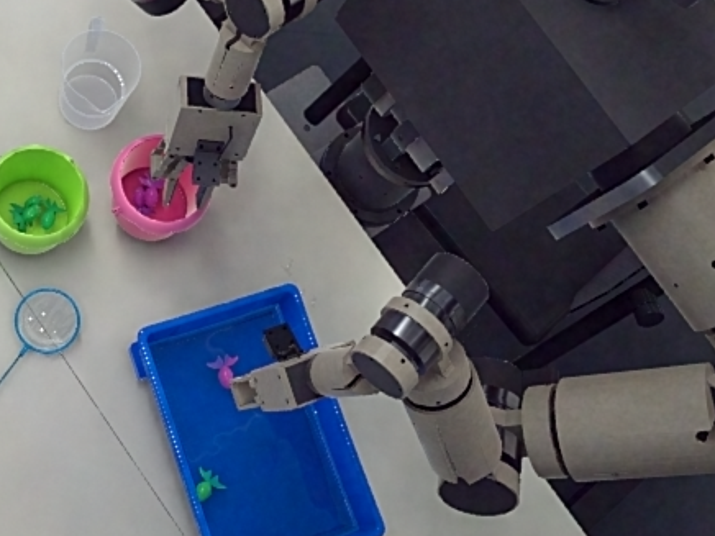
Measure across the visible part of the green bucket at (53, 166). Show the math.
Physical size ≈ 11.8 cm
Opposite edges: (11, 149), (58, 243)
Size in the image = √((58 − 11)² + (243 − 149)²) = 105 px
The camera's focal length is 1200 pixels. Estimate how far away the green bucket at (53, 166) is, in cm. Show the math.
Depth = focal length × physical size ÷ size in the image = 1200 × 11.8 ÷ 105 = 134.9 cm
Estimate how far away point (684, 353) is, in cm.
243.2
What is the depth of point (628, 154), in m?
1.095
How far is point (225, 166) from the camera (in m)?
1.281
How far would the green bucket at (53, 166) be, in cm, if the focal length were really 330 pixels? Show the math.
Depth = focal length × physical size ÷ size in the image = 330 × 11.8 ÷ 105 = 37.1 cm
